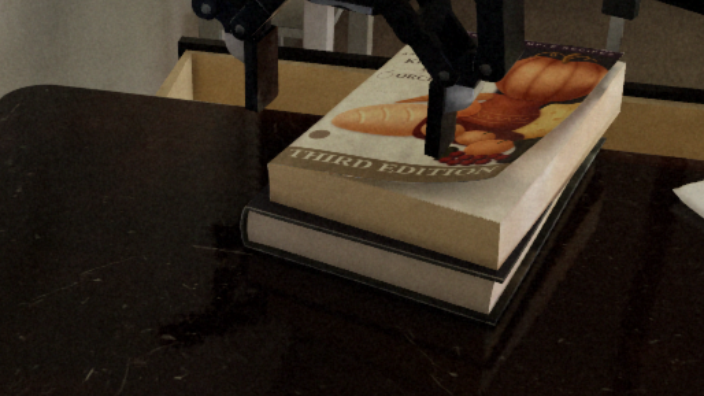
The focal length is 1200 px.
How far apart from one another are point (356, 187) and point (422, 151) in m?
0.043

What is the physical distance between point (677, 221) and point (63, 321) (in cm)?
35.3

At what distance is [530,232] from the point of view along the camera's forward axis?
63.9 centimetres

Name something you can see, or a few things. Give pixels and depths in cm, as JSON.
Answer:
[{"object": "book", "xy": [295, 244], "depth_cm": 65.5}]

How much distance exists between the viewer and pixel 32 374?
1.867ft

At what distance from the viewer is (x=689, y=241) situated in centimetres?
69.3

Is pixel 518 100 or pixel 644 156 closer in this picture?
pixel 518 100

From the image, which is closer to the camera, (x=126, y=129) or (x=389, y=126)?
(x=389, y=126)

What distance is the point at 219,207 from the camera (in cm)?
70.2

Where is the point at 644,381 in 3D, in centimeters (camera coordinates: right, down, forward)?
(13.9, 8.8, 58.9)

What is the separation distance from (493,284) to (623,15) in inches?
29.86

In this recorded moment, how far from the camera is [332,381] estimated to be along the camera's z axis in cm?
57.7

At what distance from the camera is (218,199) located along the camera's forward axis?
27.91 inches

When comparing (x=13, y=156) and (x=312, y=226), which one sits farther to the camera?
(x=13, y=156)

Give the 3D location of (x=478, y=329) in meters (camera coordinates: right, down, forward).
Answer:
(0.064, 0.067, 0.617)

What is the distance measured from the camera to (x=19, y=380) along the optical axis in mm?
565

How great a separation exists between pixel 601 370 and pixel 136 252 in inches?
10.01

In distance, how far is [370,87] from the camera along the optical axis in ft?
2.370
